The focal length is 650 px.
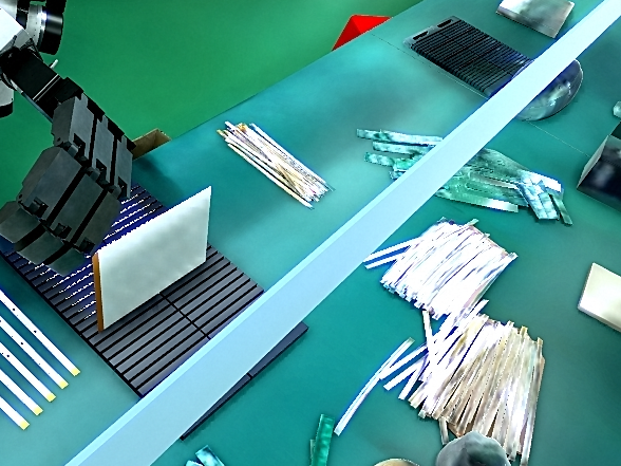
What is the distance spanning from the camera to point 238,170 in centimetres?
130.2

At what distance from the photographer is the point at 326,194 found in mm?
1319

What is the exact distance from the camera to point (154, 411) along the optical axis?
32.1 centimetres

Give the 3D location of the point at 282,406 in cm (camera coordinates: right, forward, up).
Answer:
(-4.2, 96.6, -25.6)

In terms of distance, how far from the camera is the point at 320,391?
100.2cm

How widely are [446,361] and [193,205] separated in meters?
0.480

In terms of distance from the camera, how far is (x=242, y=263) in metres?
1.136

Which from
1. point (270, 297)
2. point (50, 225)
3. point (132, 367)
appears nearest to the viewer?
point (270, 297)

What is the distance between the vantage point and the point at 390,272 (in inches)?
47.40

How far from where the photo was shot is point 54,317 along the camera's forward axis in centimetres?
96.3

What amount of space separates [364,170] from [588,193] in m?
0.527

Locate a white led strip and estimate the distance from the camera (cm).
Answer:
[24, 319], 94.5 cm

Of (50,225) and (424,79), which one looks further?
(424,79)

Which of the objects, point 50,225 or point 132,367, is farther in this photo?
point 132,367

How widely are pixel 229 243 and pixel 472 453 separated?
0.523 meters

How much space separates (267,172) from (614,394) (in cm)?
73.1

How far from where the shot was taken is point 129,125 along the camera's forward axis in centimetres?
245.3

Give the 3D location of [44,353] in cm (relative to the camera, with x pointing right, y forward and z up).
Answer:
(-38.6, 91.8, -17.5)

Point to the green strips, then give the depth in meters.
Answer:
[508,181], 1.477 meters
